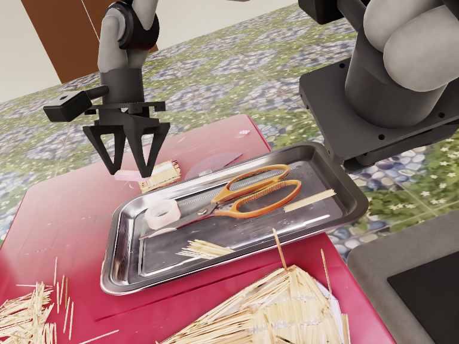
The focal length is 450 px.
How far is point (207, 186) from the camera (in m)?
0.660
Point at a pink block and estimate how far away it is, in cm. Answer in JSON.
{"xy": [137, 178], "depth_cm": 62.5}
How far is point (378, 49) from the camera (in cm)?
24.8
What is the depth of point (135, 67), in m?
0.613
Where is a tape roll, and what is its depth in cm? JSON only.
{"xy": [174, 210], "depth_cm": 60.5}
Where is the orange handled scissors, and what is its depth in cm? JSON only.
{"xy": [272, 183], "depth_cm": 59.0}
